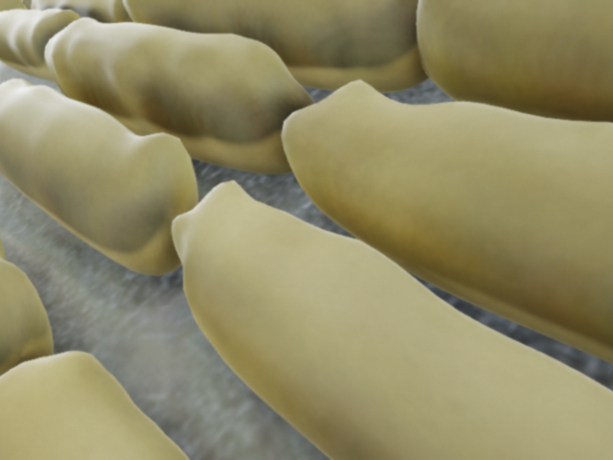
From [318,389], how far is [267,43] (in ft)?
0.439

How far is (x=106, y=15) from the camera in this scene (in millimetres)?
260

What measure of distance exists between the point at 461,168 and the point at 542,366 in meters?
0.036

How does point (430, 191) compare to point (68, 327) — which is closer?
point (430, 191)

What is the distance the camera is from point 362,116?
0.361 feet

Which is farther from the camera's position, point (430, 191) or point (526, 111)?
point (526, 111)

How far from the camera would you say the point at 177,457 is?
0.264ft

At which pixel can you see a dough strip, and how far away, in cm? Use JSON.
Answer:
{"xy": [154, 183], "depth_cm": 12.3}

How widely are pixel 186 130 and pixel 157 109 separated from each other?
0.042ft

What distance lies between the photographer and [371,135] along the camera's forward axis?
0.104 meters

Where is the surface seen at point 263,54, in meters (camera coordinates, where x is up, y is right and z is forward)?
(0.046, -0.011, 0.138)

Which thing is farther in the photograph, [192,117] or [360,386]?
[192,117]

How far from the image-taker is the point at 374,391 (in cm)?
7.3

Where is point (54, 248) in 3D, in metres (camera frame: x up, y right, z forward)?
(-0.006, -0.083, 0.171)

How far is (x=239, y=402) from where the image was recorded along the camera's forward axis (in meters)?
0.107

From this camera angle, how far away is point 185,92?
0.149 m

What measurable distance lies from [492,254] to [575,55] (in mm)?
49

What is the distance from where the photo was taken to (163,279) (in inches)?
5.58
